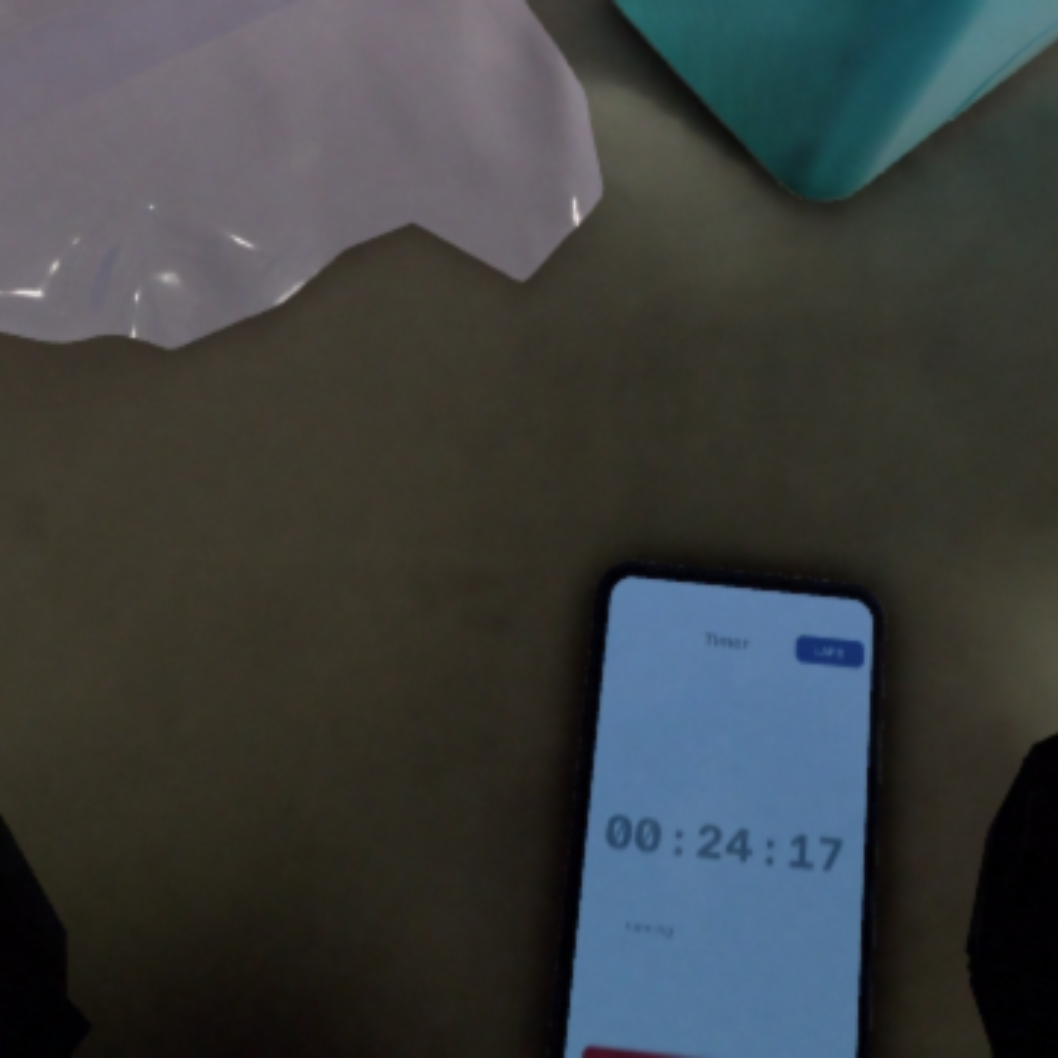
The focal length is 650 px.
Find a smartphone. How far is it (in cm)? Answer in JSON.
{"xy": [697, 827], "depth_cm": 16.6}
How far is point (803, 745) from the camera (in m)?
0.169
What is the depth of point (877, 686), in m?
0.172
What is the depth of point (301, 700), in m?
0.181
